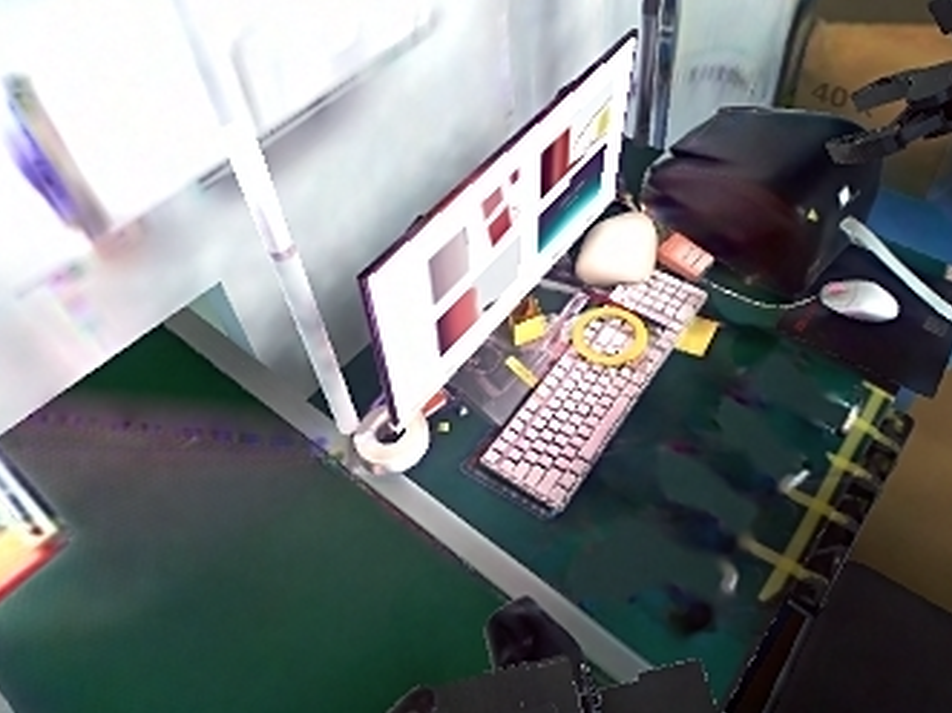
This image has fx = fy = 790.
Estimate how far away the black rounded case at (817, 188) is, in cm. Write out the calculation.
True size ≈ 27.8 cm
Opposite edges: (801, 292), (830, 115)
Size in pixels = sqrt((830 - 801)^2 + (292 - 115)^2) = 179 px
Distance from the camera = focal length * true size / size in pixels = 790 * 27.8 / 179 = 122.7 cm
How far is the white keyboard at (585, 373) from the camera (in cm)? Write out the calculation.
True size ≈ 12.2 cm
Opposite edges: (561, 356), (632, 406)
Size in pixels = sqrt((632 - 561)^2 + (406 - 356)^2) = 87 px
Distance from the camera = focal length * true size / size in pixels = 790 * 12.2 / 87 = 110.8 cm
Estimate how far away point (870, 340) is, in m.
1.138
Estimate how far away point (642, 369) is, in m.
1.102
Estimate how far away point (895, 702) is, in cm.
123.0
